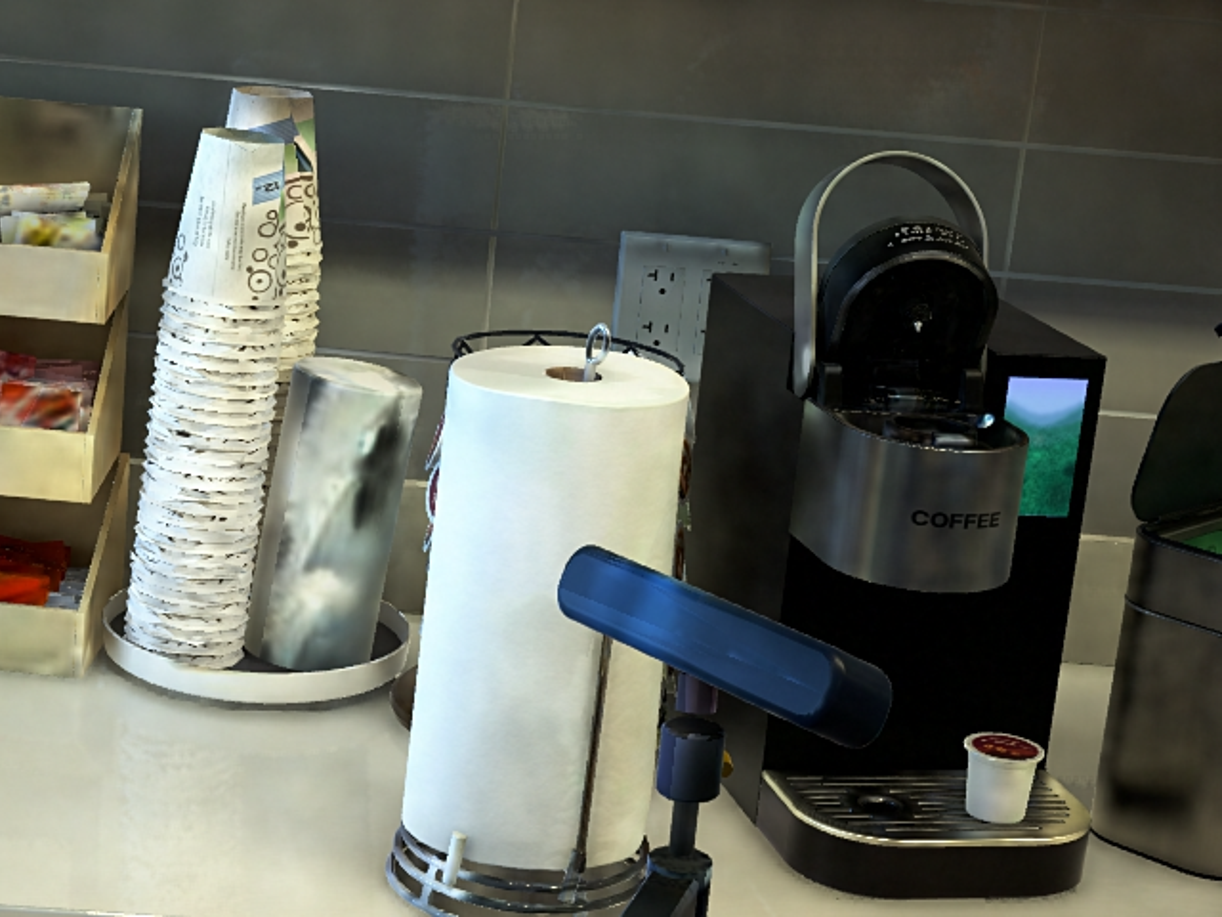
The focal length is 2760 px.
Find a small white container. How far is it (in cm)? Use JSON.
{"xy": [1003, 778], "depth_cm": 174.7}
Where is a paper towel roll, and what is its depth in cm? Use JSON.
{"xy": [489, 669], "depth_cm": 160.5}
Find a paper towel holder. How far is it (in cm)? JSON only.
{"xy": [571, 883], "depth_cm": 162.7}
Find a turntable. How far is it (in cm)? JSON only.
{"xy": [231, 686], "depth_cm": 194.7}
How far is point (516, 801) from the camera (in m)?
1.620
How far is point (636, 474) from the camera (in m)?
1.574
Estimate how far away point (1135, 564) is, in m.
1.822
